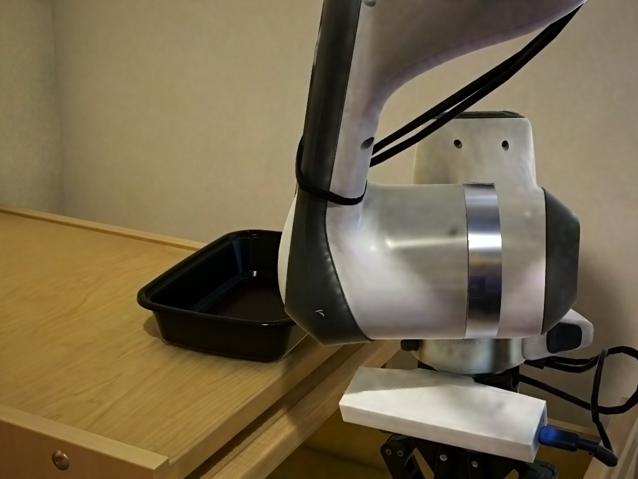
Input: Is the point at (249,322) nearer the camera than the black container at (243,294), or is it the reverse?
Output: the point at (249,322)
Input: Looking at this photo, what's the depth of the point at (350,192)?
Output: 52.1 cm
Input: Camera distance of the point at (200,30)?
Output: 109.5 cm
Input: Determine whether the point at (281,0) is positioned farther from the camera than the point at (397,87).
Output: yep
